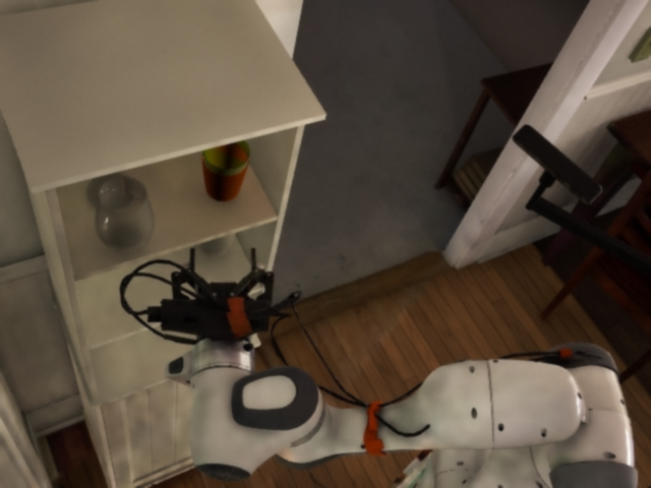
How wide is the clear stemless glass @ (126,229) where the fingers would close on it (mm)?
Answer:
roughly 85 millimetres
If I drew a straight line from the clear stemless glass @ (126,229) to the orange cup @ (223,192), how long would it be (mm)?
Answer:
roughly 188 millimetres
What is the distance between the camera and the clear stemless glass @ (126,229) (mm)?
Answer:
roughly 1087 millimetres
